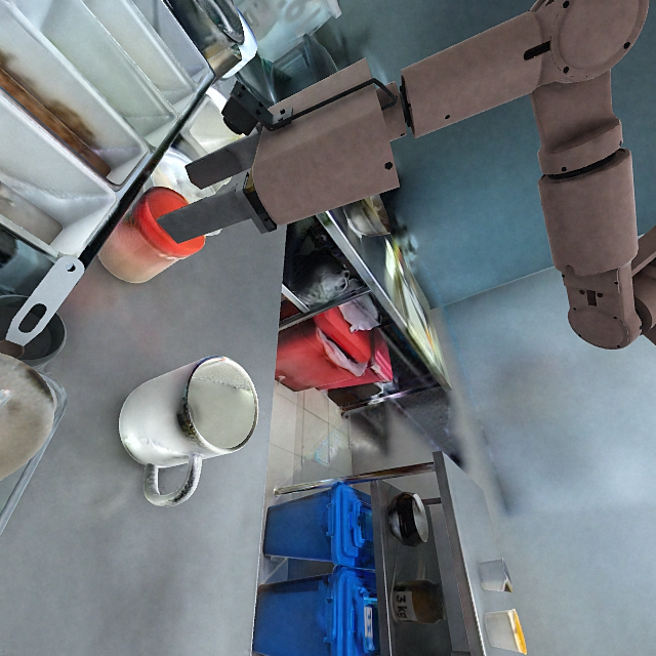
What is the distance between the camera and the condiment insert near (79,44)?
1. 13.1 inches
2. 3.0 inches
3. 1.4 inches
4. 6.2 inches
1
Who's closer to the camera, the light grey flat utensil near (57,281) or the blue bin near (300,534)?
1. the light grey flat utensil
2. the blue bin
1
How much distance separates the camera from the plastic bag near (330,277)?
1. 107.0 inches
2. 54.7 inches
2
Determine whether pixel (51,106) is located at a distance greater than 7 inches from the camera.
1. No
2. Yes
2
